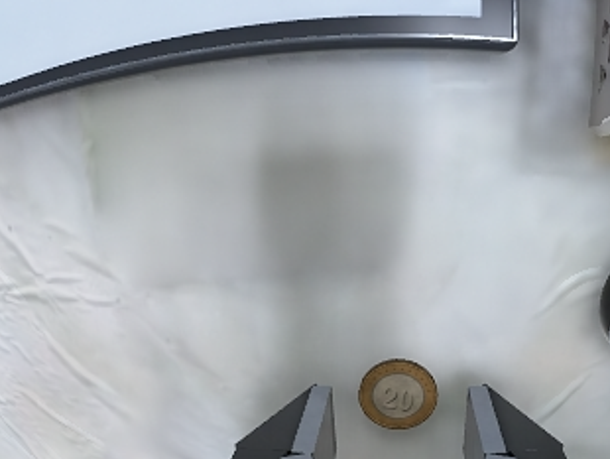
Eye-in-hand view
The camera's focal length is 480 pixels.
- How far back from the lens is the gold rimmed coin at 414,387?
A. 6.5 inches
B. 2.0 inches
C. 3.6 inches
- A. 6.5 inches
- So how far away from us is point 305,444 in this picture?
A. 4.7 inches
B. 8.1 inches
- A. 4.7 inches
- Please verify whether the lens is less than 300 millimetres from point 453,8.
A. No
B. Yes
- B. Yes
